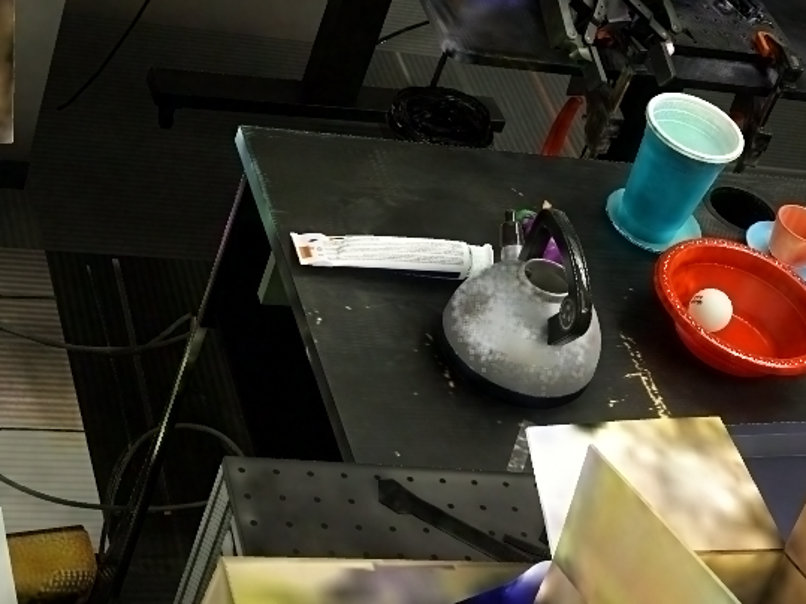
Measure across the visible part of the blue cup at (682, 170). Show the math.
True size ≈ 14.1 cm
Edge pixels: (662, 243), (702, 100)
Size in pixels = √((702 - 662)² + (243 - 100)²) = 148 px
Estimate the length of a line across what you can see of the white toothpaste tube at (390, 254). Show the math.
True size ≈ 15.6 cm
Edge pixels: (294, 246), (470, 261)
Size in pixels = √((470 - 294)² + (261 - 246)²) = 177 px
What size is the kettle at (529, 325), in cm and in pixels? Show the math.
True size ≈ 15.0 cm
Edge pixels: (486, 395), (580, 244)
Size in pixels = √((580 - 486)² + (395 - 244)²) = 178 px
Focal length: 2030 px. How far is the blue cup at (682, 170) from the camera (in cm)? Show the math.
Depth = focal length · true size / size in pixels = 2030 · 14.1 / 148 = 193.4 cm
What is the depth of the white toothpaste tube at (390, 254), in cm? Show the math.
Depth = focal length · true size / size in pixels = 2030 · 15.6 / 177 = 178.9 cm
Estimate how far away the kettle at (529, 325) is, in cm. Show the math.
Depth = focal length · true size / size in pixels = 2030 · 15.0 / 178 = 171.1 cm
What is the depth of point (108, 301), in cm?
280.1
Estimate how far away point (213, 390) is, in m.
2.73
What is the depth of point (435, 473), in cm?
148.6
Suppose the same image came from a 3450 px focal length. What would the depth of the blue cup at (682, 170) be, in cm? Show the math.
Depth = focal length · true size / size in pixels = 3450 · 14.1 / 148 = 328.7 cm
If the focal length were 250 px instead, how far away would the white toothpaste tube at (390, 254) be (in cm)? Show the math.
Depth = focal length · true size / size in pixels = 250 · 15.6 / 177 = 22.0 cm
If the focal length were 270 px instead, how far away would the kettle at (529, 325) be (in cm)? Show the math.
Depth = focal length · true size / size in pixels = 270 · 15.0 / 178 = 22.8 cm
